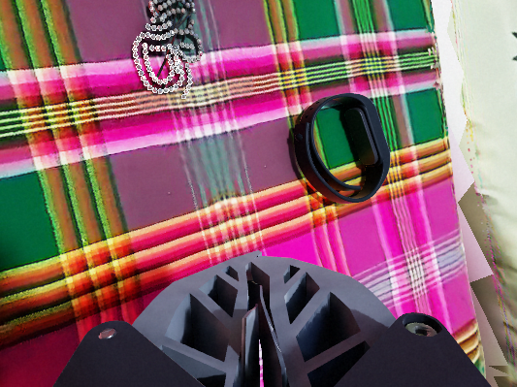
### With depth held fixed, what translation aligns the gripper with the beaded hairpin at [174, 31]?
Left 1.5 in / up 3.2 in.

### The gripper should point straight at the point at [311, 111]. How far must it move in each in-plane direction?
Right 1.3 in / up 1.6 in.

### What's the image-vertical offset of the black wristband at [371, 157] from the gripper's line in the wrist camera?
Up 0.5 in.

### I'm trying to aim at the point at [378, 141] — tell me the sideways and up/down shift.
Right 3.0 in / up 0.9 in.

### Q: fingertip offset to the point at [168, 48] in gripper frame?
Left 1.6 in / up 2.9 in / forward 3.6 in.

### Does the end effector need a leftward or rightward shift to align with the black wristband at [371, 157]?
Right.

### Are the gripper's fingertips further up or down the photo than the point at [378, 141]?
Down.

